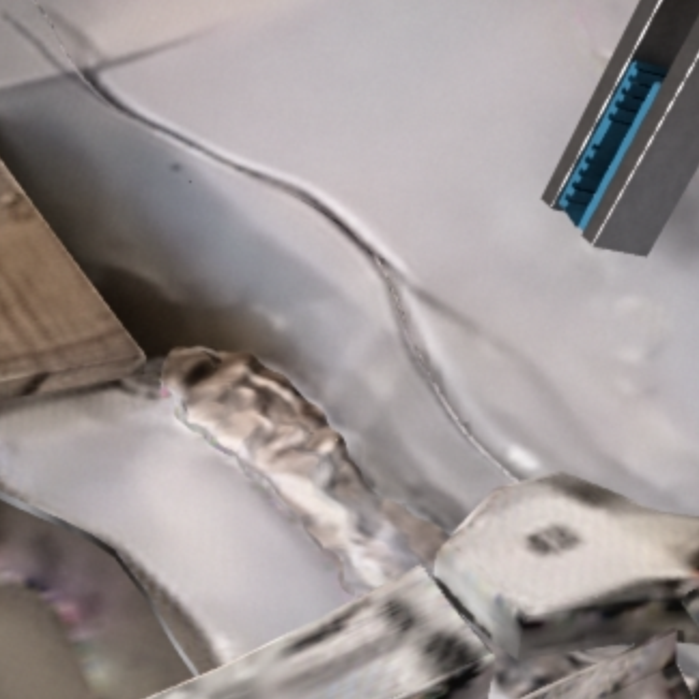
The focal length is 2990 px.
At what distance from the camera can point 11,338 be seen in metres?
0.824

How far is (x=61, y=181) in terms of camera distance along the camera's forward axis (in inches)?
35.04

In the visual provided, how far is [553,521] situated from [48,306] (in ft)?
0.719

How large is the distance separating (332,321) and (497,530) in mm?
197

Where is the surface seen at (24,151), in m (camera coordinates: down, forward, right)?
(-0.059, 0.897, -0.097)

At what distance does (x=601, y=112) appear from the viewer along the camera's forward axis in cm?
82.1

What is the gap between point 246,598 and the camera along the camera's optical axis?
2.483ft

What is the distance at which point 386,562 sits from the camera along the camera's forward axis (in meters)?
0.769

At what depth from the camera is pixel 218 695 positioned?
663 millimetres

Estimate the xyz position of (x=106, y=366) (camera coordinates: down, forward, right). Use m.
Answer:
(0.005, 0.823, -0.067)

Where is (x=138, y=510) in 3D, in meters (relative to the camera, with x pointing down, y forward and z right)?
(0.042, 0.785, -0.055)

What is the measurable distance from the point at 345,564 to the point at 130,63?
223 mm

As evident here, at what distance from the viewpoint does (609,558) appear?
2.148 ft

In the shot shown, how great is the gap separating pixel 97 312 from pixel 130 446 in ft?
0.155

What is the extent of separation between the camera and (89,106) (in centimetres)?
91.1

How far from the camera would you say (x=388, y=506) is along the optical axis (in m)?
0.790
